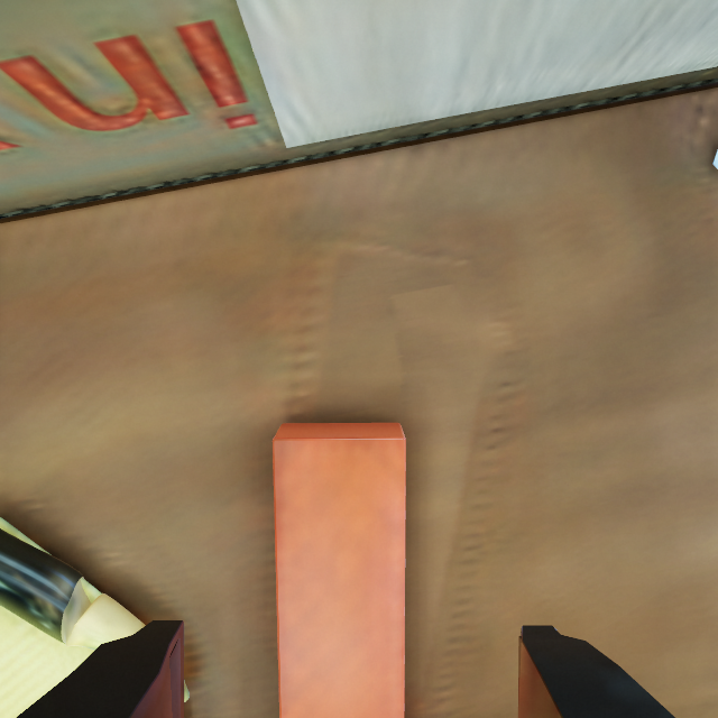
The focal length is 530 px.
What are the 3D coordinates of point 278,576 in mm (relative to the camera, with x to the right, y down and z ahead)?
(-17, 47, 116)

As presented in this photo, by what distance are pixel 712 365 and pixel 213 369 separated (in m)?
0.12

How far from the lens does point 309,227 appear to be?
12.0 centimetres

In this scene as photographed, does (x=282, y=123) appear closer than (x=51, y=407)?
Yes

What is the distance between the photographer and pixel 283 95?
9.1 centimetres

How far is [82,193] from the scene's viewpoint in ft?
0.40

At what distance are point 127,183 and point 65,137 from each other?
2.4cm

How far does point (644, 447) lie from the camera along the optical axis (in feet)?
0.41

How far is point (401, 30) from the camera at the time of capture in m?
0.08

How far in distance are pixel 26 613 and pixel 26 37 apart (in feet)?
0.39

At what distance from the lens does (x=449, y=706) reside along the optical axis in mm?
134

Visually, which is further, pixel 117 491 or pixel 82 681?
pixel 117 491

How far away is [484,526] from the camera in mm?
129

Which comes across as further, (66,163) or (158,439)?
(158,439)

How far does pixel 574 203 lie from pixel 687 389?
0.168ft

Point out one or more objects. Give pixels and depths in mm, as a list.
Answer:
- orange block [349, 611]: 117 mm

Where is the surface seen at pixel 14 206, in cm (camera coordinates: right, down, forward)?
(-7.8, -3.4, 12.1)

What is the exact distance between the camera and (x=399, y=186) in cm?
11.9
